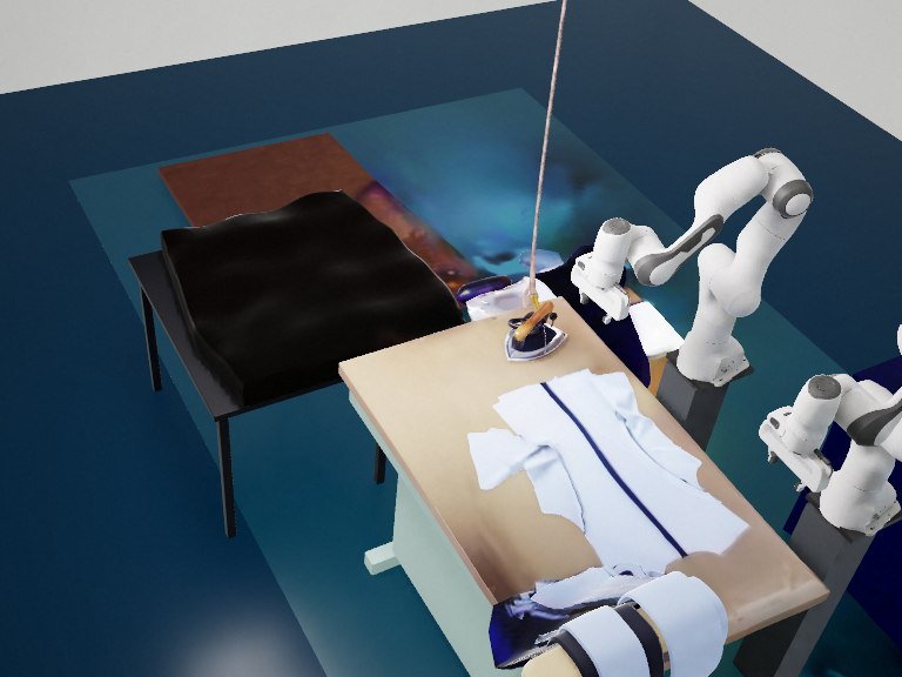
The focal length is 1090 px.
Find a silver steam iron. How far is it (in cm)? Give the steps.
Position in the image: (527, 328)
Edges: (523, 317), (543, 357)
Apparent size = √((543 - 523)² + (357 - 317)²) = 45 px
Real size ≈ 13.6 cm
Distance from the camera = focal length · real size / apparent size = 1090 · 13.6 / 45 = 329.4 cm
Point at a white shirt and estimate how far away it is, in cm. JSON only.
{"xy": [610, 442], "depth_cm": 299.9}
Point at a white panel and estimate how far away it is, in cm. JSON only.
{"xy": [651, 320], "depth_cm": 379.6}
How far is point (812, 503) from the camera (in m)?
2.893
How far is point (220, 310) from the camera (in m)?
3.387
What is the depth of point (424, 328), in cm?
338.3
